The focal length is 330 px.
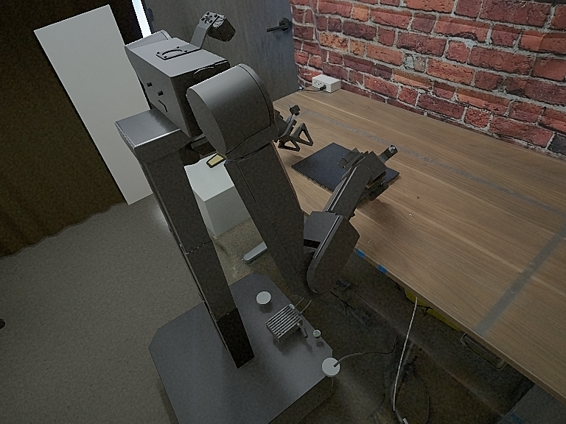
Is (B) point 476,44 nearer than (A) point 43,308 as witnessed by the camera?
Yes

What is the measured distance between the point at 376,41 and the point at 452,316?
3.800 ft

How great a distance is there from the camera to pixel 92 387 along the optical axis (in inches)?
61.42

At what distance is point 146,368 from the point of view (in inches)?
63.03

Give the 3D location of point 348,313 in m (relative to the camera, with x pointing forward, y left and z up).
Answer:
(1.699, -0.336, -0.520)

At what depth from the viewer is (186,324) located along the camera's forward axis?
147.5cm

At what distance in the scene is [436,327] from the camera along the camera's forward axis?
1.598 m

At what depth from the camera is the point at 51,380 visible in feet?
5.266

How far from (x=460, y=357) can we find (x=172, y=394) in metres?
1.227

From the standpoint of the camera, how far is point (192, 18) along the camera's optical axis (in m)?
2.278

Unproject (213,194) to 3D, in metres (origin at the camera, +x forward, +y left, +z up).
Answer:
(2.046, 0.427, 0.106)

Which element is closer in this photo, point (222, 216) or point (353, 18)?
point (353, 18)

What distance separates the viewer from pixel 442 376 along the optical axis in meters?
1.432

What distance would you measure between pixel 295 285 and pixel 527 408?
1136 mm

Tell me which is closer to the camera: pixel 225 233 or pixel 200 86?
pixel 200 86

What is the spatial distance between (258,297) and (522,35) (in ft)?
4.295

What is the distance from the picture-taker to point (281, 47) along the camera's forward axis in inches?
101.68

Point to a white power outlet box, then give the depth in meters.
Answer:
(322, 81), 1.652 meters
